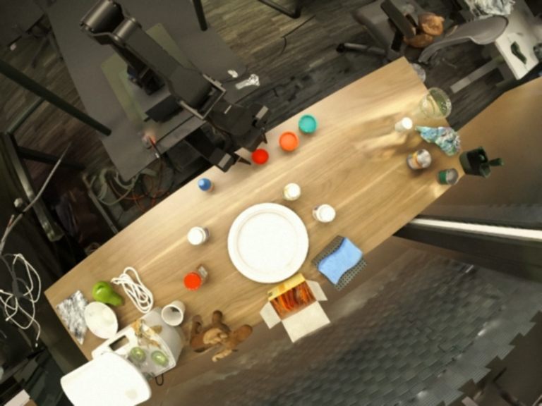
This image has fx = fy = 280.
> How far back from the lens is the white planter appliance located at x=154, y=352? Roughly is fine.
62 centimetres
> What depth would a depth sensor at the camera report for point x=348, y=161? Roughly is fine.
78 centimetres
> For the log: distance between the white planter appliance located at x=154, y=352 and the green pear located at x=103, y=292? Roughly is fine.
24 centimetres
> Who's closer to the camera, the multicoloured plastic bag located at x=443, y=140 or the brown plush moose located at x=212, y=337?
The brown plush moose
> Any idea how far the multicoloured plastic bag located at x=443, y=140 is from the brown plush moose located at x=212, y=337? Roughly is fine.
88 centimetres
